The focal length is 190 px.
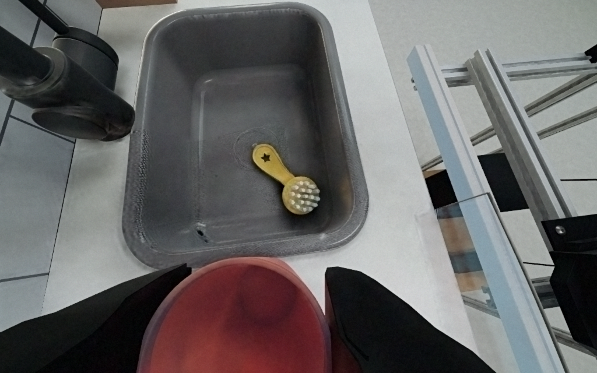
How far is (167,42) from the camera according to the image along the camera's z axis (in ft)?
0.618

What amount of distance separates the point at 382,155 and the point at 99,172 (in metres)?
0.225

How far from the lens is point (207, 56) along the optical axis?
0.225 metres

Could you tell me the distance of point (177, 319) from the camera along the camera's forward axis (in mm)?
49

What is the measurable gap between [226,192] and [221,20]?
0.583 feet

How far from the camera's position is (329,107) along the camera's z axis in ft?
0.579

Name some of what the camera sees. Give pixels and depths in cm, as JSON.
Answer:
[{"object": "yellow brush", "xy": [305, 201], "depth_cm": 18.8}]

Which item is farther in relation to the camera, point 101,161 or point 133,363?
point 101,161

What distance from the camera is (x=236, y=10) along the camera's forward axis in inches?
7.33

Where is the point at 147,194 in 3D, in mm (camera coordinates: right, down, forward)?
(-117, 6, 145)

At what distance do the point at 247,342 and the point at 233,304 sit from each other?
0.62 inches

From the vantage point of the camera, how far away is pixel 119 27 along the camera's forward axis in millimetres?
186

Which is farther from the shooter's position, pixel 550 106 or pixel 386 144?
pixel 550 106

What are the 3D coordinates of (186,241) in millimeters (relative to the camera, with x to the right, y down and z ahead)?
(-103, 50, 171)

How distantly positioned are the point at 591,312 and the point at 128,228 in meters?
0.353

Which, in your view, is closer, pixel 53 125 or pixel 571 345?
pixel 53 125

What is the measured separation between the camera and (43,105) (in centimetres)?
10.8

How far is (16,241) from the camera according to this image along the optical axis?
0.375 ft
